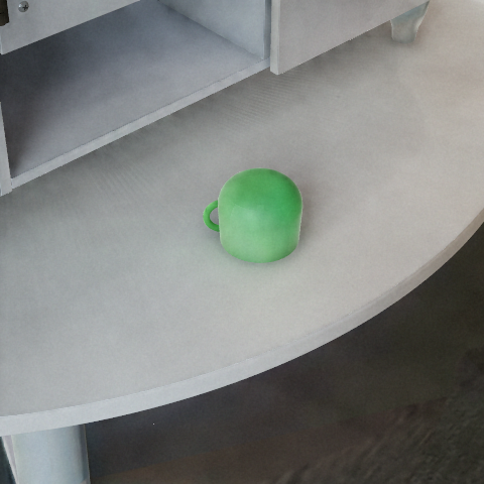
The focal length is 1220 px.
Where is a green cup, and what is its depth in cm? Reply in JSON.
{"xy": [261, 196], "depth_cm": 87.3}
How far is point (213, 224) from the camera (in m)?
0.91
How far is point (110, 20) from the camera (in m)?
1.01
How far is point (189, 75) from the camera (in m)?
0.95
